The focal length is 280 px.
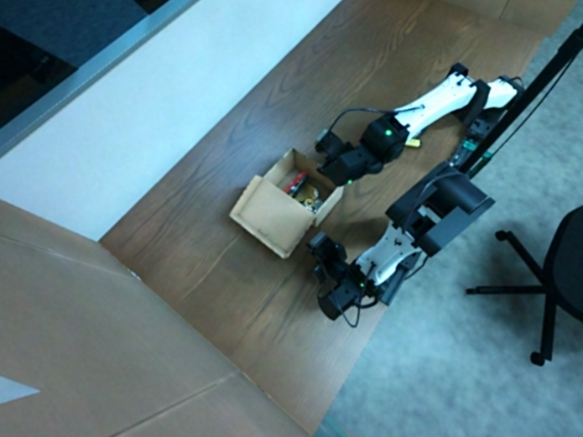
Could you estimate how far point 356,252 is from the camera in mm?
815

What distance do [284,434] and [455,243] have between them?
54.64 inches

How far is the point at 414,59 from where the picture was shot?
1.096 metres

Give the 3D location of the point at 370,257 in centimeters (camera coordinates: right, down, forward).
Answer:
(14.8, 7.4, 53.4)

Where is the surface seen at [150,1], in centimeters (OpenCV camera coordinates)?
(-33.2, -51.3, 66.1)

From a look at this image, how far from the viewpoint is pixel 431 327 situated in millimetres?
1403

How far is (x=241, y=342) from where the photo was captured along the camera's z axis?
74.0cm

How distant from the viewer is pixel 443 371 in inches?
52.35

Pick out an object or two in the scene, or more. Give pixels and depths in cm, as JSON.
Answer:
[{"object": "brown cardboard box", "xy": [273, 229], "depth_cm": 78.8}]

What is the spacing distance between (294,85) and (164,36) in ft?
1.659

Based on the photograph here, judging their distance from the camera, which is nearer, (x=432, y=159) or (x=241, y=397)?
(x=241, y=397)

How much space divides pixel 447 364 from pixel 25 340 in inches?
61.16

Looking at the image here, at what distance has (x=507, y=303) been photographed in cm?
142.6

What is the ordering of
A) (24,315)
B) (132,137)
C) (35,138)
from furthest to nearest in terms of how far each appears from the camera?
(132,137)
(35,138)
(24,315)

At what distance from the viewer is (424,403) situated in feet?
4.222

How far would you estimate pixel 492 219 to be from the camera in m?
1.598

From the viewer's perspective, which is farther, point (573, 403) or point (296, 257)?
point (573, 403)

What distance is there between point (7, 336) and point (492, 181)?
2066 millimetres
